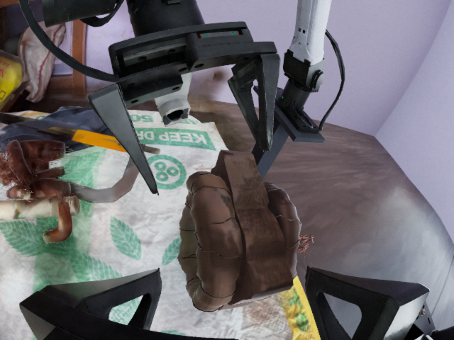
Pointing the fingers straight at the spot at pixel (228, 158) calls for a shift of 3 millimeters to the left and 73 millimeters up.
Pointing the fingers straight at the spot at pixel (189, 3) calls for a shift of 32 millimeters to the left and 189 millimeters up.
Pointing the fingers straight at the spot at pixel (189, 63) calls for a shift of 30 millimeters to the left and 138 millimeters up.
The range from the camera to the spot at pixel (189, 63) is 124 millimeters.
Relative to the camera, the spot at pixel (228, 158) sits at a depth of 152 millimeters.
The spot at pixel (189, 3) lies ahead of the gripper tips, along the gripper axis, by 15 millimeters.
